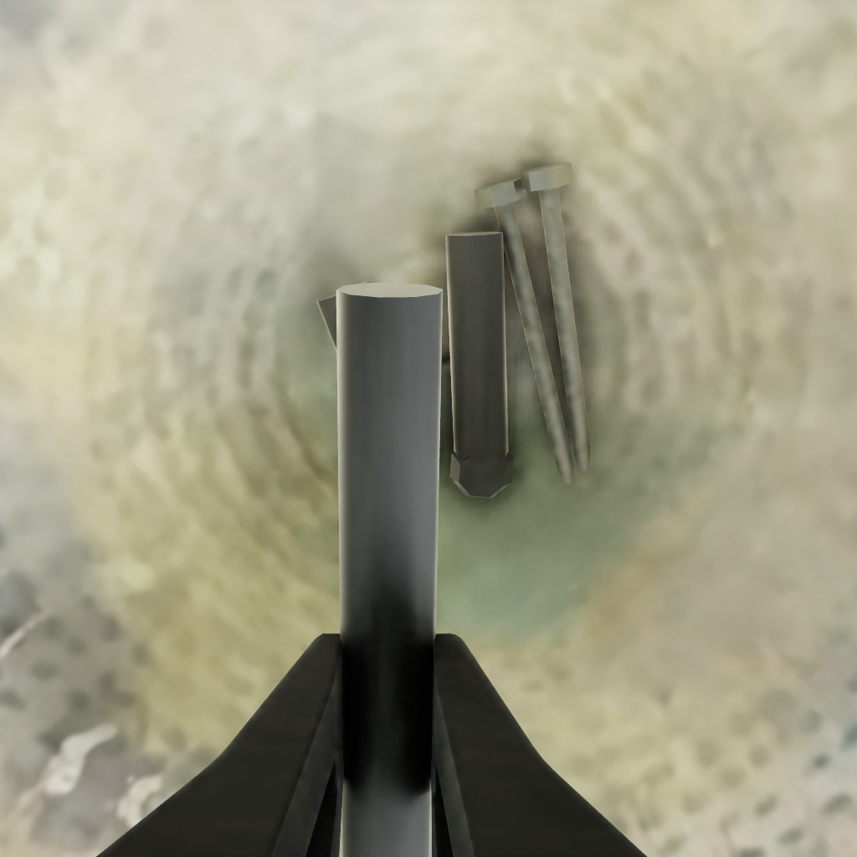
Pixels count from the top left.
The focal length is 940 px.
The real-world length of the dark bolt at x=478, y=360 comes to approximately 0.07 m.
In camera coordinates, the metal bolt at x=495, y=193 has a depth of 0.25 m.
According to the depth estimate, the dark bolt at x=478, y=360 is 0.26 m from the camera.
